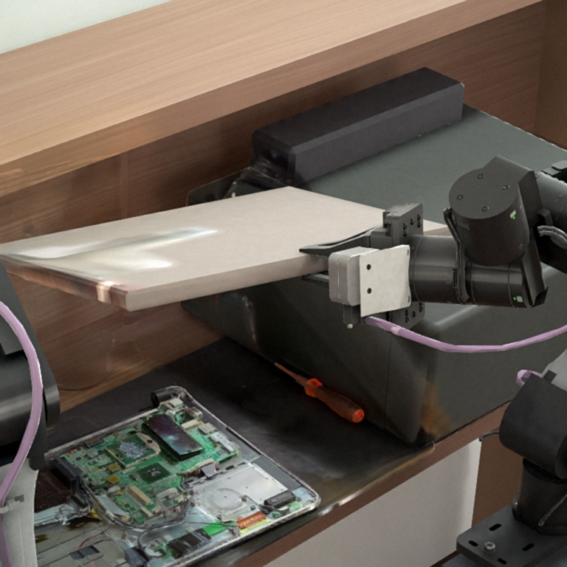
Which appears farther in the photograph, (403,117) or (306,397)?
(403,117)

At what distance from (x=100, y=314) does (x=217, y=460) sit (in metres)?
0.328

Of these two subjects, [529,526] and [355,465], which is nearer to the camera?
[529,526]

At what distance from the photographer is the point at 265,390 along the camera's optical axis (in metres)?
2.052

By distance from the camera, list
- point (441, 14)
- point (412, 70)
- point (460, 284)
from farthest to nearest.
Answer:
point (412, 70)
point (441, 14)
point (460, 284)

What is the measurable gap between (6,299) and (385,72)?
1.143m

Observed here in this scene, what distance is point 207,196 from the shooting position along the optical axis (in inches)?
83.09

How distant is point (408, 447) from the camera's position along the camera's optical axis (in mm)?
1975

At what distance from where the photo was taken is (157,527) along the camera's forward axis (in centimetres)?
180.1

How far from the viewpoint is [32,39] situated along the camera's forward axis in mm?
1983

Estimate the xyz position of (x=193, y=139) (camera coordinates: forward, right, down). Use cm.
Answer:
(217.0, -10.2, -16.4)

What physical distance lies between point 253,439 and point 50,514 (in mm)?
254

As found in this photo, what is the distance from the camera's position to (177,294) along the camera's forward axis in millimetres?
1568

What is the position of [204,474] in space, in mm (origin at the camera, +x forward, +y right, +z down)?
(1892, -78, 190)

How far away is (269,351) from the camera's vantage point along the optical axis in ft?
6.868

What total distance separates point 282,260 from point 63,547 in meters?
0.373

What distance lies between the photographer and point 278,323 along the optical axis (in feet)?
6.779

